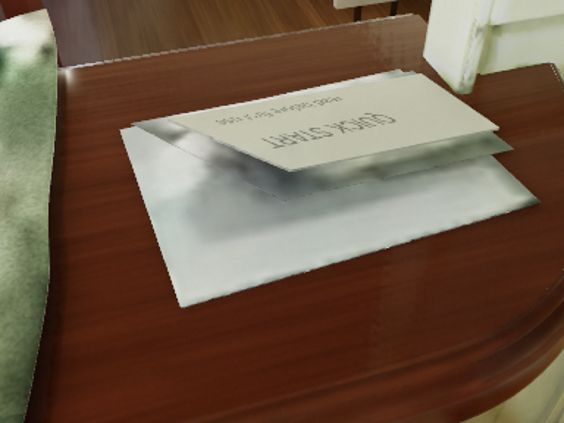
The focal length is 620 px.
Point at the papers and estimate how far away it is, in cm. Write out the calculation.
Pixel: (417, 141)
Endpoints: (149, 218), (487, 119)
Apparent size = sqrt((487 - 149)^2 + (218 - 119)^2) = 352 px
True size: about 18.6 cm
Depth = focal length * true size / apparent size = 620 * 18.6 / 352 = 32.8 cm
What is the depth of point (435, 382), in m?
0.242
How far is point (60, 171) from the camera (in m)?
0.317
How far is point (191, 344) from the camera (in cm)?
24.6
